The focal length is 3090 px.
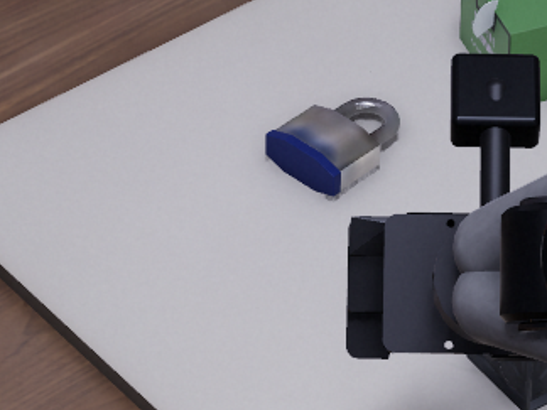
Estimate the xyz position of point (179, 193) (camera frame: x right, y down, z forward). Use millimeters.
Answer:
(-54, -7, 1773)

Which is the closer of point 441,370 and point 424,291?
point 424,291

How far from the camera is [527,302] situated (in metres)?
1.324

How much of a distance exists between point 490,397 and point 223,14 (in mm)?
378

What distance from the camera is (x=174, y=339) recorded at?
5.523 feet

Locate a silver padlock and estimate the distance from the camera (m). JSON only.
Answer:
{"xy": [328, 161], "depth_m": 1.758}

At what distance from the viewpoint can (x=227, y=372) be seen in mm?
1664

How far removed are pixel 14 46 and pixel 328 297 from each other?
12.03 inches

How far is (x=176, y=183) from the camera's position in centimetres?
177.9

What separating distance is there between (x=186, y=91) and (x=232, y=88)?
2.7 centimetres

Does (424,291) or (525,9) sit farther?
(525,9)

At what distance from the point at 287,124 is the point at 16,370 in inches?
8.88

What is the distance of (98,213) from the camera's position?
69.33 inches

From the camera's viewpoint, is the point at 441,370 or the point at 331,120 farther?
the point at 331,120

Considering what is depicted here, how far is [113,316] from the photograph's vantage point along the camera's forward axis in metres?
1.698

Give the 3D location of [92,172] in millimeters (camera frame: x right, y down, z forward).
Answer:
(-105, -19, 1787)

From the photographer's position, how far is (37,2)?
1927 millimetres

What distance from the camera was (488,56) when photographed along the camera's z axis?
4.773 ft
